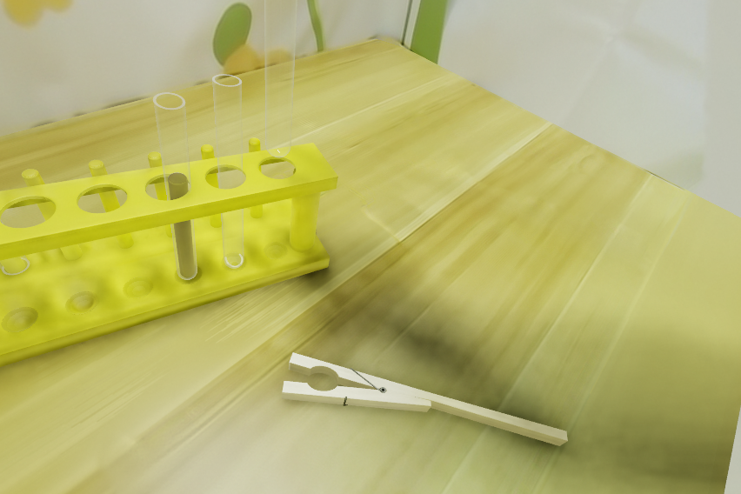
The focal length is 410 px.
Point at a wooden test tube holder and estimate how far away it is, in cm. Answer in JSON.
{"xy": [415, 401], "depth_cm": 25.3}
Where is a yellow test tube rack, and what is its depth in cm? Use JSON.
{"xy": [56, 296], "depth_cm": 25.6}
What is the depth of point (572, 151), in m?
0.522
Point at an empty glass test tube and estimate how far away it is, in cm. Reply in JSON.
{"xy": [223, 89], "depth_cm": 20.3}
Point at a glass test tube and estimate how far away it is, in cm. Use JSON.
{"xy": [176, 136], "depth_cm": 19.3}
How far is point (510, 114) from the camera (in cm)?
56.3
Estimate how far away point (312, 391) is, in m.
0.246
